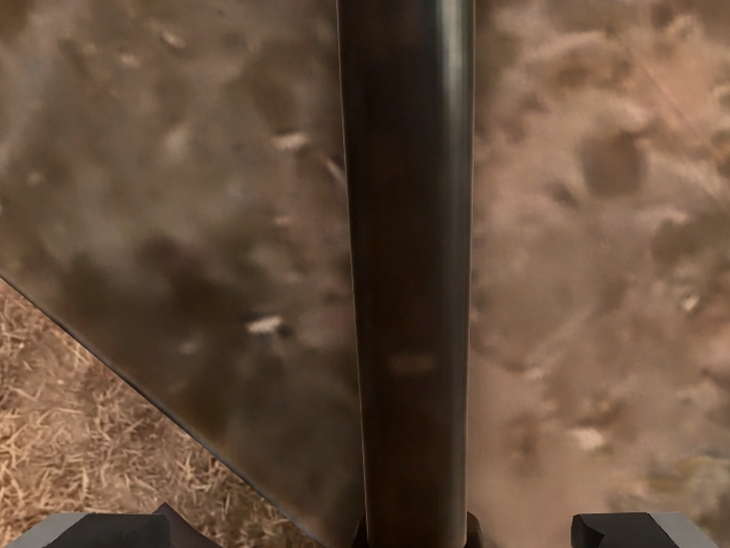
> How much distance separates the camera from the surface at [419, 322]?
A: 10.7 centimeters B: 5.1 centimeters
A
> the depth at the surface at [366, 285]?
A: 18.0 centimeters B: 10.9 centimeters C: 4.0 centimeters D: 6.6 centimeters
B
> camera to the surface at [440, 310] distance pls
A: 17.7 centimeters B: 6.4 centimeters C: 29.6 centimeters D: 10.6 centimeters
D
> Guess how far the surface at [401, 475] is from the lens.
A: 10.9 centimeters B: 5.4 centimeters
A
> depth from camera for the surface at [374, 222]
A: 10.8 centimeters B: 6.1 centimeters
A
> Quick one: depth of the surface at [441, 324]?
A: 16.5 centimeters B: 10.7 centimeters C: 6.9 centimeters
B
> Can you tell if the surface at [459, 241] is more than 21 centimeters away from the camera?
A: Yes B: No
B
